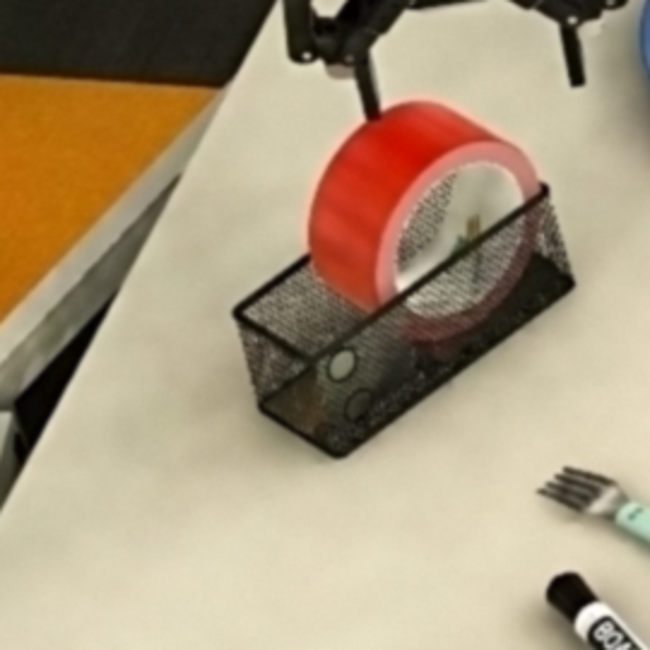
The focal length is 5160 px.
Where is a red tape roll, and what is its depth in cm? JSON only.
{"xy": [374, 220], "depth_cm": 231.5}
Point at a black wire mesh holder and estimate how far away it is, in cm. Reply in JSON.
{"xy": [427, 278], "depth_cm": 233.2}
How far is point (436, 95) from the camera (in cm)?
253.2
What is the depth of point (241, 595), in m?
2.298
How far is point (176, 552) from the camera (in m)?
2.330
